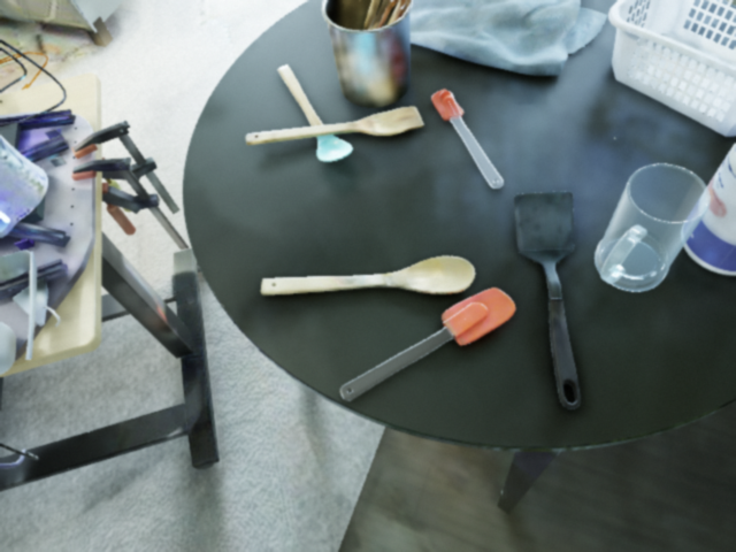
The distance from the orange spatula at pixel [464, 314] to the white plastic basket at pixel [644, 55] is 23.9 inches.
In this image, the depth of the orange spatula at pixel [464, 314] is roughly 29.1 inches.
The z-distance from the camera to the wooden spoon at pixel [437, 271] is 30.9 inches.
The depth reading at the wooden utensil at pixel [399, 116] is 37.4 inches.
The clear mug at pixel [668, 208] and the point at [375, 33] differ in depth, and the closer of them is the clear mug at pixel [668, 208].
